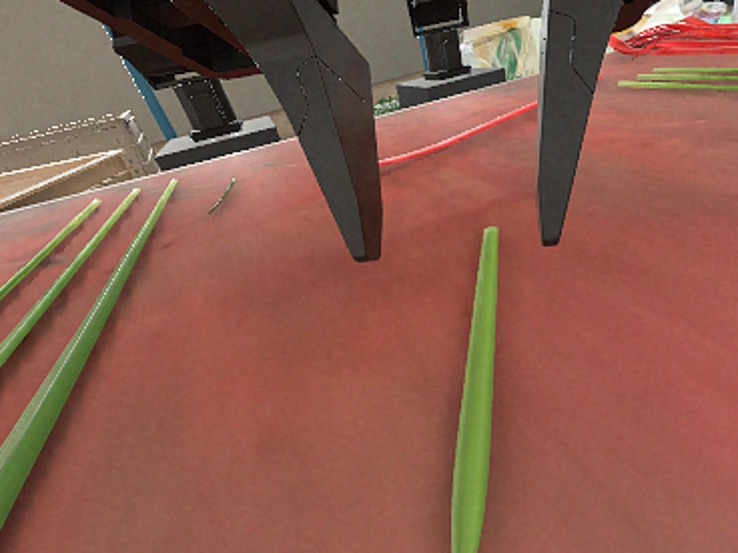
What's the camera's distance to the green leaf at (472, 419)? Seen from the camera, the green leaf at (472, 419) lies at a depth of 7.5 centimetres.
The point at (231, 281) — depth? Relative to the camera, the point at (231, 281) sits at a depth of 16.5 centimetres.
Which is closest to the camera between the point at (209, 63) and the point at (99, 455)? In the comparison between the point at (209, 63) and the point at (99, 455), the closer to the camera is the point at (99, 455).
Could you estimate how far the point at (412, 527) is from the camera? The estimated depth of the point at (412, 527) from the camera is 6.7 centimetres.
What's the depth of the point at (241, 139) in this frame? In camera coordinates, the point at (241, 139) has a depth of 51.3 centimetres.
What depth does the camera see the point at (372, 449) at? In this image, the depth of the point at (372, 449) is roughly 8.2 centimetres.
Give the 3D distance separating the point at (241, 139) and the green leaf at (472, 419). Going straight from the point at (241, 139) to the green leaf at (472, 419) covers 51.2 centimetres.
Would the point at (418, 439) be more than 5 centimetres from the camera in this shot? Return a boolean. True
